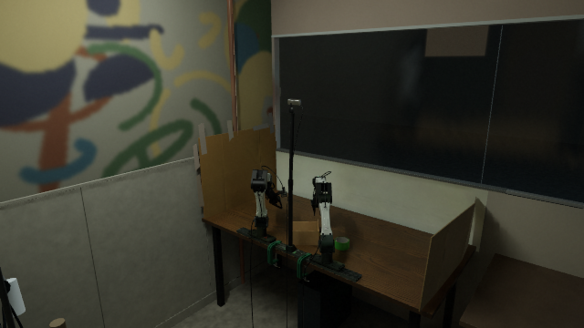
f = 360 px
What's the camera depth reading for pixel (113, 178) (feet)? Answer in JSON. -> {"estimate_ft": 7}
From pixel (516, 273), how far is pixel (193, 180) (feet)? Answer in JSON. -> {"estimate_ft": 7}
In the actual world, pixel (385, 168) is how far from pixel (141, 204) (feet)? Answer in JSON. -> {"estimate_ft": 5}
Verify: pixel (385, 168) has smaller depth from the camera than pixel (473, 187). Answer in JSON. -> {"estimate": false}
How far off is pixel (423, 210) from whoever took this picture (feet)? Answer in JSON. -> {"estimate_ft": 8}
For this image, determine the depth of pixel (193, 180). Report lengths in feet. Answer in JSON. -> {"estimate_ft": 8}
